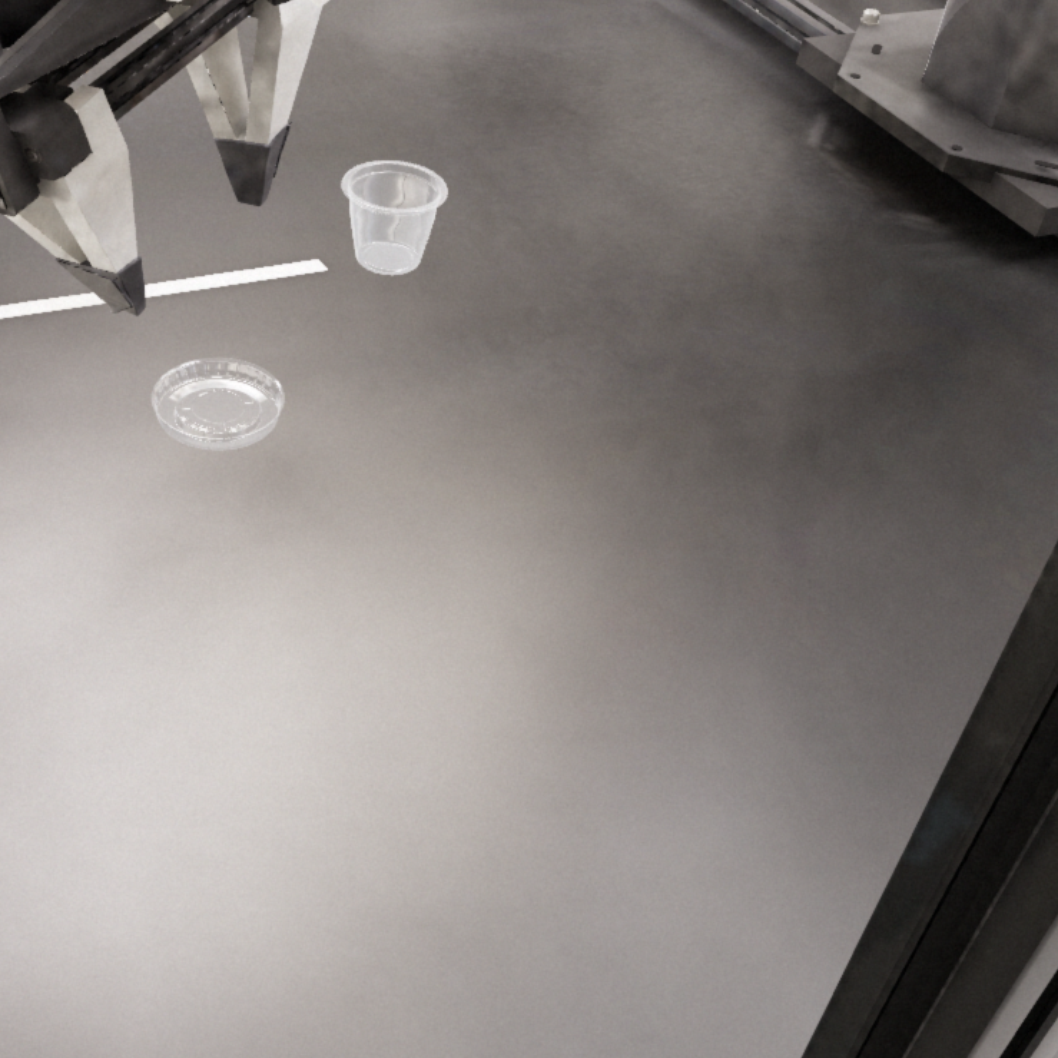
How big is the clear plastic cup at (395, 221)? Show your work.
Real size ≈ 4.9 cm
Endpoints: (395, 160), (395, 274)
Apparent size = 274 - 160 = 114 px
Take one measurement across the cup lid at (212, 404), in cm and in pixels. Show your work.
Real size ≈ 4.6 cm
Endpoints: (152, 404), (283, 404)
Apparent size = 283 - 152 = 131 px
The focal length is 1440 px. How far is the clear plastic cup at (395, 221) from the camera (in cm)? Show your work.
Depth = focal length * real size / apparent size = 1440 * 4.9 / 114 = 61.9 cm
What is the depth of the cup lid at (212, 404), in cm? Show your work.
Depth = focal length * real size / apparent size = 1440 * 4.6 / 131 = 50.6 cm
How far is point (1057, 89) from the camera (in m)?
0.656
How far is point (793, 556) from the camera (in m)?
0.482
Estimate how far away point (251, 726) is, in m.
0.406
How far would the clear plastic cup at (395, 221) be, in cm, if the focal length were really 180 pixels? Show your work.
Depth = focal length * real size / apparent size = 180 * 4.9 / 114 = 7.7 cm
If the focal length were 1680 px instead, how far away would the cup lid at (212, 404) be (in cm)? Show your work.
Depth = focal length * real size / apparent size = 1680 * 4.6 / 131 = 59.0 cm
